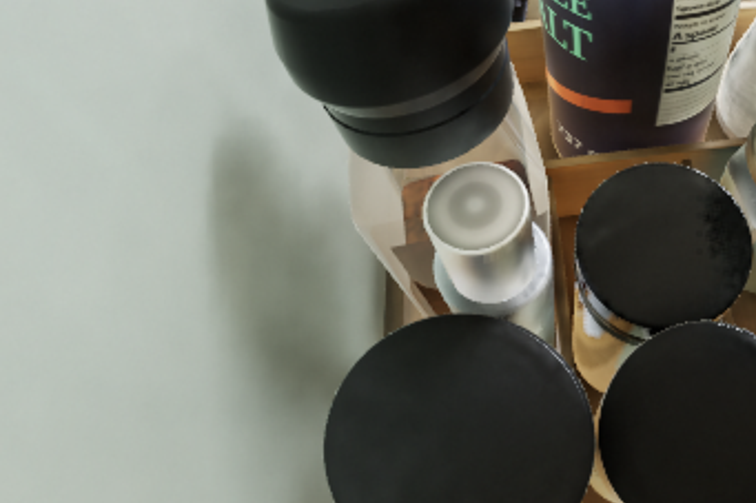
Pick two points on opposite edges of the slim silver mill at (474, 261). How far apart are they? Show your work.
Physical size ≈ 2.5 cm
Endpoints: (434, 270), (549, 247)
Size in the image = √((549 − 434)² + (270 − 247)²) = 117 px
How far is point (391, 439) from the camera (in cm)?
8.7
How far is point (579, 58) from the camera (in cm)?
18.3
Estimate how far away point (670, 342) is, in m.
0.103
